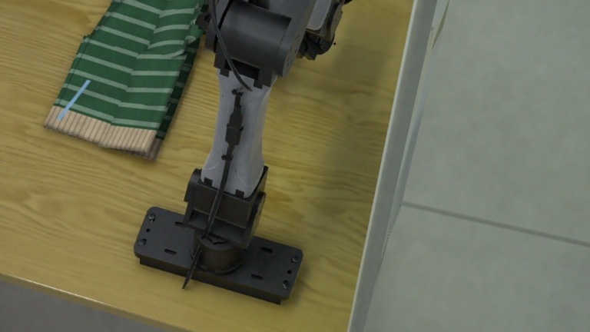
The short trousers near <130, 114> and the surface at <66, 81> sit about 0.10 meters from each other.
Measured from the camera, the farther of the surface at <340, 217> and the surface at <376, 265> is the surface at <340, 217>.
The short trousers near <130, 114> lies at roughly 2.47 meters from the camera.
